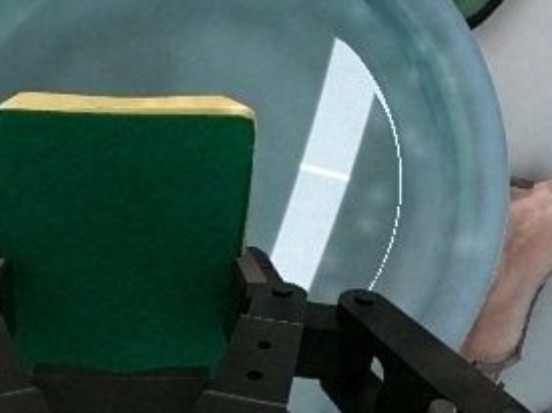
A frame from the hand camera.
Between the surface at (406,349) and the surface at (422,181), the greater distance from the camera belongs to the surface at (422,181).
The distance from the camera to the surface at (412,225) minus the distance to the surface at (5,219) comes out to 116 mm.
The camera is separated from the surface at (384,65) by 201 mm.
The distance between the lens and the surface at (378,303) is 115 mm.
